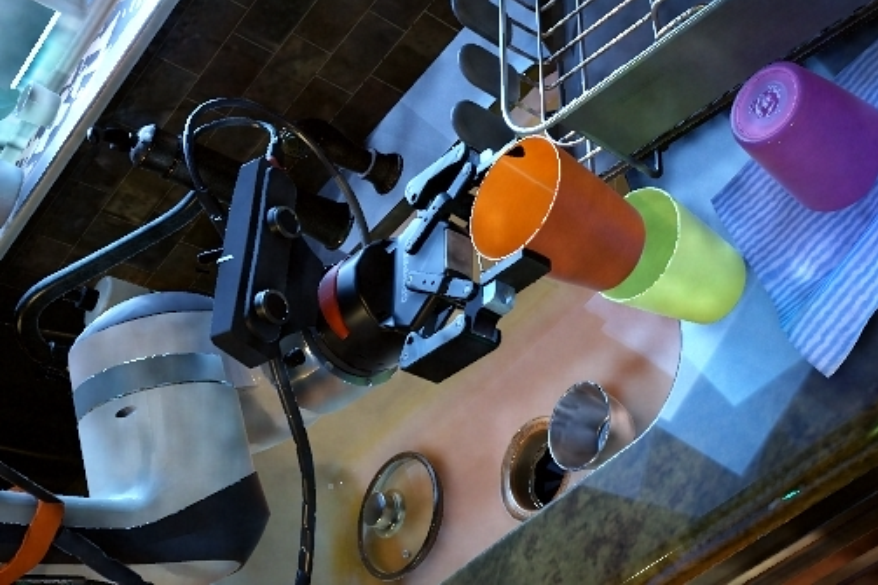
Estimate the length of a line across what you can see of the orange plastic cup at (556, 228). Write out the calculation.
Physical size ≈ 10.3 cm
Edges: (485, 175), (624, 279)
Size in the image = sqrt((624 - 485)^2 + (279 - 175)^2) = 174 px
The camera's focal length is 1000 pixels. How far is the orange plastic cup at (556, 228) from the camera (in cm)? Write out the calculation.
Depth = focal length * physical size / size in the image = 1000 * 10.3 / 174 = 59.2 cm
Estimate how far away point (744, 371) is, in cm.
63.8
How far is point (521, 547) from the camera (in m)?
0.734
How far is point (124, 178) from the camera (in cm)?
111.6
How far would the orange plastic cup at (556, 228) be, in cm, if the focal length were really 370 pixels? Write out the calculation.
Depth = focal length * physical size / size in the image = 370 * 10.3 / 174 = 21.9 cm
